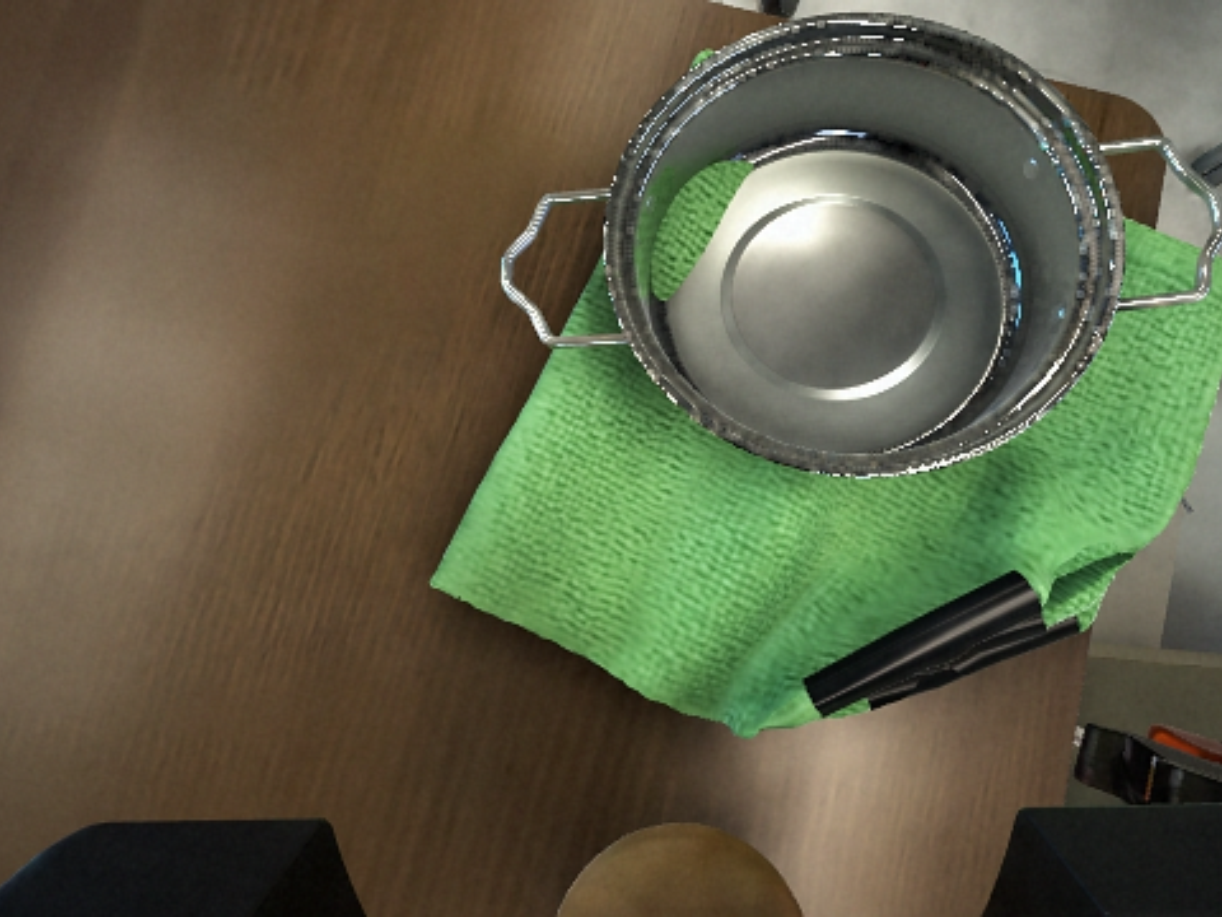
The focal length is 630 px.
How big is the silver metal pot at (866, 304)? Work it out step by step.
Actual size ≈ 10.1 cm
Edge pixels: (639, 124), (1089, 365)
Size in pixels = √((1089 − 639)² + (365 − 124)²) = 510 px
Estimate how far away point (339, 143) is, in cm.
17.0
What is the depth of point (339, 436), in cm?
16.2
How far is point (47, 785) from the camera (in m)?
0.15
